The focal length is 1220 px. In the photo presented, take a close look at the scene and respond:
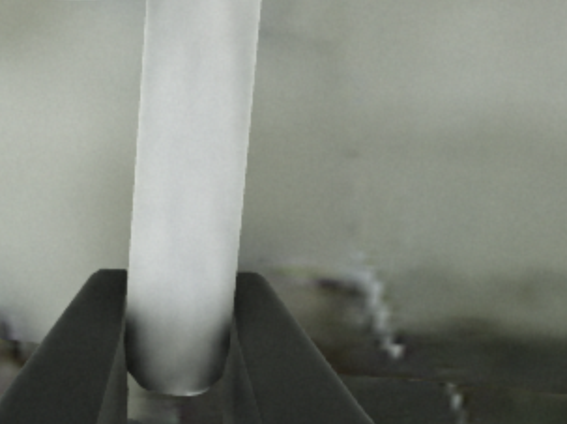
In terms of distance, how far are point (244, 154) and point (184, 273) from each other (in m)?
0.01

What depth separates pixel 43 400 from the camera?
83mm

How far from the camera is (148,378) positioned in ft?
0.33

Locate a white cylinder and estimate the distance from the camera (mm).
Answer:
[193, 247], 97 mm

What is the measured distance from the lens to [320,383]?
88 millimetres

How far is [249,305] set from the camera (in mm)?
103

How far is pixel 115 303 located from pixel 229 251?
0.01 meters

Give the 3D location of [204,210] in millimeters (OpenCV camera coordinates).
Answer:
(-6, 0, 97)

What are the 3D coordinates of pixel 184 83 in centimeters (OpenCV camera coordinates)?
(-0.8, -1.0, 9.3)

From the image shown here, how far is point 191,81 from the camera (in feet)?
0.31

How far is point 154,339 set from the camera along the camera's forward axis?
0.10m

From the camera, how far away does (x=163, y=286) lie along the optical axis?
0.323 feet

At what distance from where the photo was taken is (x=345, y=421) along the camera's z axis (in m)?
0.08
